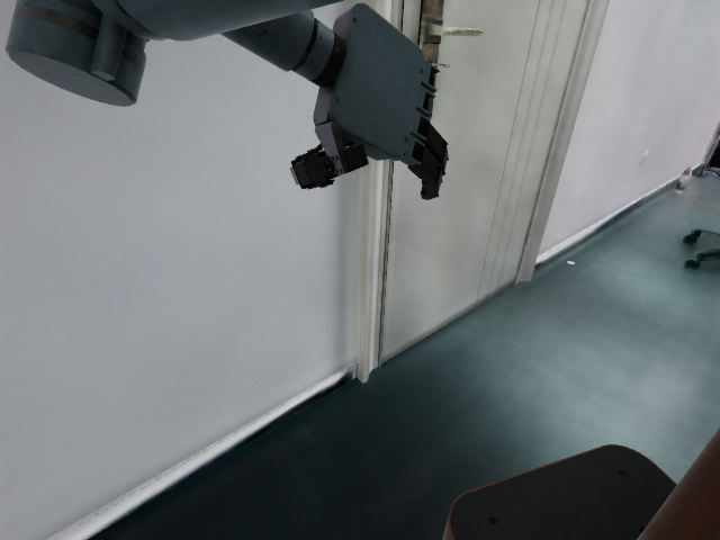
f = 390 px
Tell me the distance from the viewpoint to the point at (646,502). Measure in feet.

2.4 ft.

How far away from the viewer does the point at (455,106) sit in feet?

3.6 ft.

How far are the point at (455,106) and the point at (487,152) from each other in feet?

0.9 ft.

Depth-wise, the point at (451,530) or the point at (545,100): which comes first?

The point at (451,530).

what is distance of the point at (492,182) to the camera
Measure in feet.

4.6 ft.

